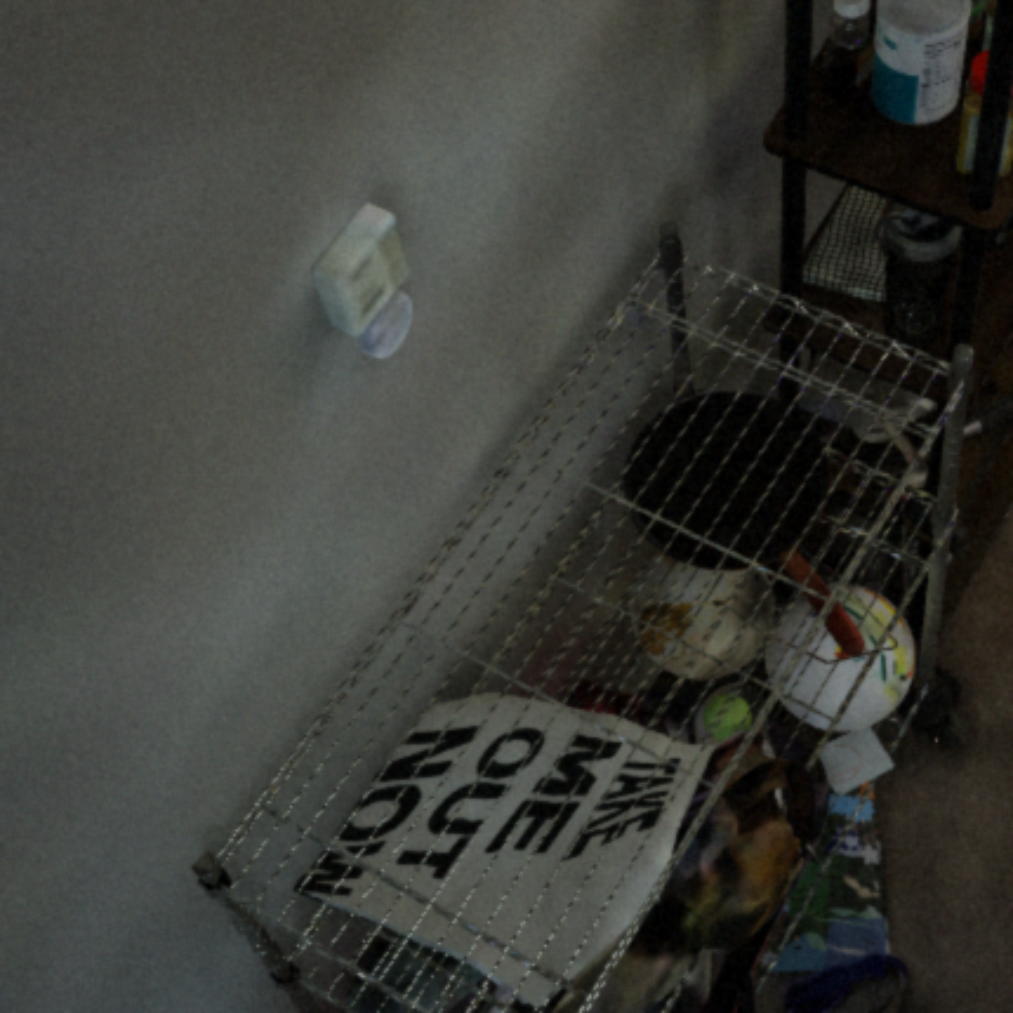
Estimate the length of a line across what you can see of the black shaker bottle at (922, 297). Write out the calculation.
Real size ≈ 7.1 cm
Edges: (886, 296), (944, 299)
Size in pixels = √((944 − 886)² + (299 − 296)²) = 58 px
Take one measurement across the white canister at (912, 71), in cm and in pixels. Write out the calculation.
Real size ≈ 9.9 cm
Edges: (871, 67), (960, 76)
Size in pixels = √((960 − 871)² + (76 − 67)²) = 89 px
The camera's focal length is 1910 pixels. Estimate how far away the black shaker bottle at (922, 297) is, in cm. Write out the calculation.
Distance = focal length × real size ÷ size in pixels = 1910 × 7.1 ÷ 58 = 233.8 cm
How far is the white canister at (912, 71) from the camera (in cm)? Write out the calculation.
Distance = focal length × real size ÷ size in pixels = 1910 × 9.9 ÷ 89 = 212.5 cm
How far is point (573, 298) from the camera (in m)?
2.170
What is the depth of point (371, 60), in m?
1.602
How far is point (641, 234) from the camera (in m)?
2.274
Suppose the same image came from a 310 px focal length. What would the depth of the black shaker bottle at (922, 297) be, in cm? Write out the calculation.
Distance = focal length × real size ÷ size in pixels = 310 × 7.1 ÷ 58 = 37.9 cm
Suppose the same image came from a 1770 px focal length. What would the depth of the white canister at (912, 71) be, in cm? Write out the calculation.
Distance = focal length × real size ÷ size in pixels = 1770 × 9.9 ÷ 89 = 196.9 cm
